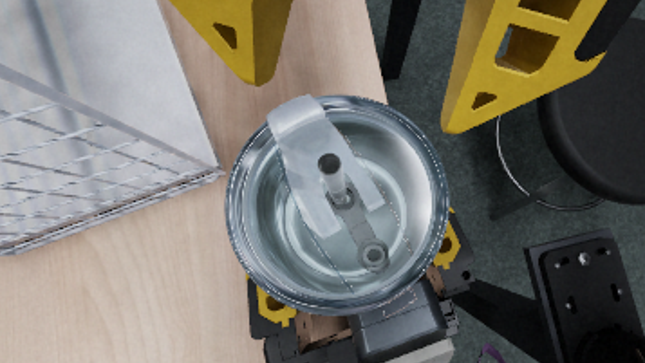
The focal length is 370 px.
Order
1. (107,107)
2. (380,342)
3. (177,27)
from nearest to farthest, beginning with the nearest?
(380,342)
(107,107)
(177,27)

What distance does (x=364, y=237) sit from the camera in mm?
152

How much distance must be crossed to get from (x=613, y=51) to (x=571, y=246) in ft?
1.58

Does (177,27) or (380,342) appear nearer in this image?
(380,342)

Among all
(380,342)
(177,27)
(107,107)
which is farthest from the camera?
(177,27)

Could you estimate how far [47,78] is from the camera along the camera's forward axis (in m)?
0.33

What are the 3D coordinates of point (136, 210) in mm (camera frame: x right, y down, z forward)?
(-130, 20, 323)

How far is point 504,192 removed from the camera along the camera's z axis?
929 mm

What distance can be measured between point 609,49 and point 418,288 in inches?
25.30

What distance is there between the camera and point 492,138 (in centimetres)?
95.2

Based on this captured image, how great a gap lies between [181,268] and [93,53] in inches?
6.96

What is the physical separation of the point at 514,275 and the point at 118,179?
91.2 cm

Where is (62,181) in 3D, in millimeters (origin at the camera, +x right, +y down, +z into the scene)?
(-174, -2, 317)

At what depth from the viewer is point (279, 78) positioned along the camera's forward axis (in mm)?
330

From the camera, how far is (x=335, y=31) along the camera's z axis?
332 millimetres

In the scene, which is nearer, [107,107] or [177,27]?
[107,107]

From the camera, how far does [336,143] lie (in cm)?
15.7

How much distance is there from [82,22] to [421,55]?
0.85 meters

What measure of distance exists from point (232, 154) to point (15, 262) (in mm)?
163

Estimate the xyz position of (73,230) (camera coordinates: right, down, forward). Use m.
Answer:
(-0.170, 0.034, 0.324)

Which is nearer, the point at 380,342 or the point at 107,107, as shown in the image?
the point at 380,342

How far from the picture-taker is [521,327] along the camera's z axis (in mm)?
376

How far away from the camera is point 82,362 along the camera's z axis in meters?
0.31
